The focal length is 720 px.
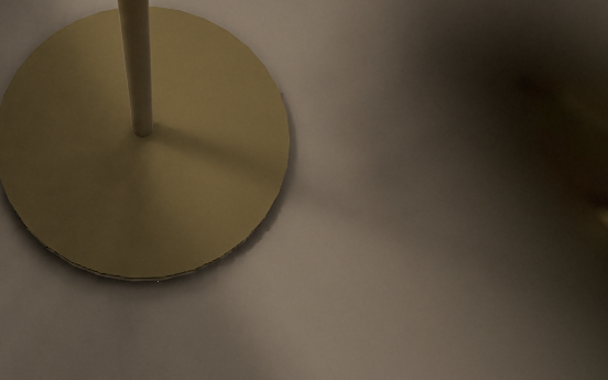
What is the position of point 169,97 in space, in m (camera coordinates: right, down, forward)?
(-0.128, -0.088, 0.676)

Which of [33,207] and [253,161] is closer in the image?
[33,207]

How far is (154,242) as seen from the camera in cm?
63.5

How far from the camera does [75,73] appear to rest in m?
0.67

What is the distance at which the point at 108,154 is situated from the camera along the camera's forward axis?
25.43 inches

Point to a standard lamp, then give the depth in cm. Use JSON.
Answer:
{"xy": [150, 142], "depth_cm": 65.6}

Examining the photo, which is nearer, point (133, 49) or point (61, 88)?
point (133, 49)

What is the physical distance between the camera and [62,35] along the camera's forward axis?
2.243ft

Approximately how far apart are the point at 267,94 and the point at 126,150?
0.15m

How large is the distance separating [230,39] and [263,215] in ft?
0.61

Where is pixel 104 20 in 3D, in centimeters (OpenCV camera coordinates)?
(-20.0, -17.1, 69.8)

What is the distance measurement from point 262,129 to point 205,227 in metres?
0.11

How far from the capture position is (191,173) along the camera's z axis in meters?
0.66

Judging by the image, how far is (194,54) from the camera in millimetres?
702

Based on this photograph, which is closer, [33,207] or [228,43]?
[33,207]

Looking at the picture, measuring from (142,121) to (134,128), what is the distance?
1.02 inches

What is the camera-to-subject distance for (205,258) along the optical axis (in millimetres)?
642

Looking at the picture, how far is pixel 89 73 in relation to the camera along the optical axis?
0.67 m
